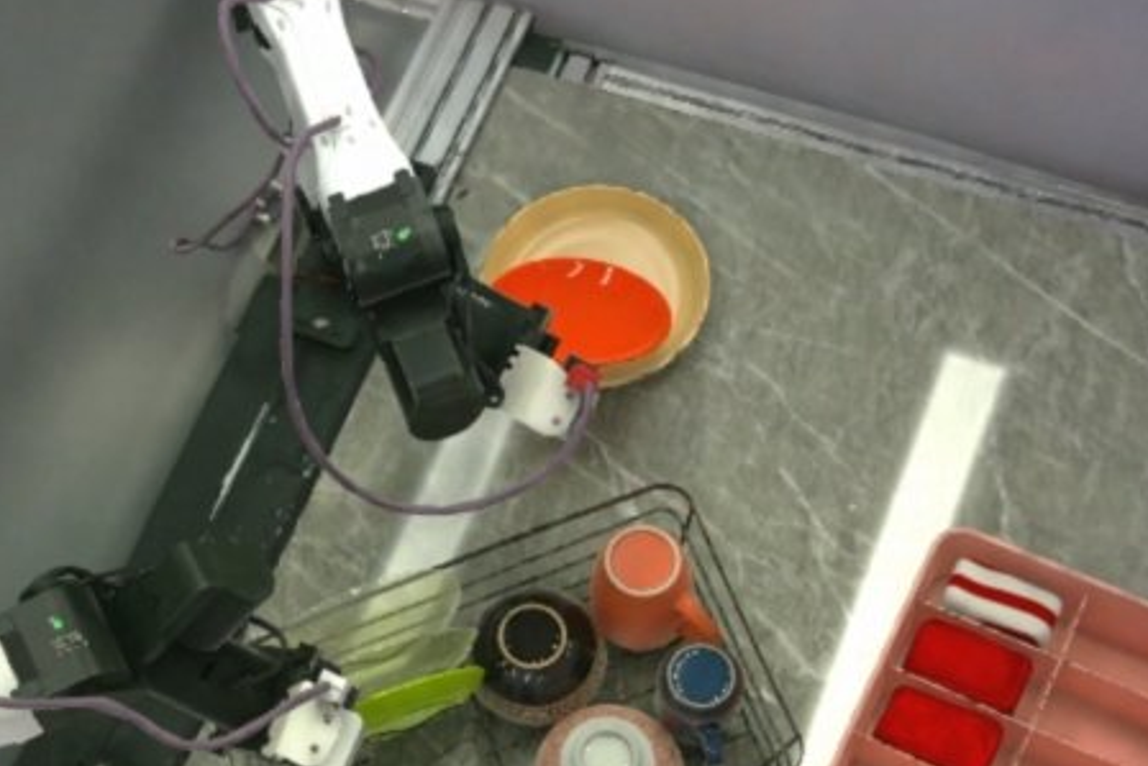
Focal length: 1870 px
What depth would a depth sensor at the camera report for the red folded cloth seen at (957, 744)? (in meters) Round it. Use a full sentence. Answer: The range from the camera to the red folded cloth seen at (957, 744) is 1.4 m.
How far apart are the dark blue mug seen at (695, 695) and the orange mug seen at (639, 575) in real space, point to point? (in meters) Round it. Use a full sentence. Answer: Measured point to point, the dark blue mug seen at (695, 695) and the orange mug seen at (639, 575) are 0.1 m apart.
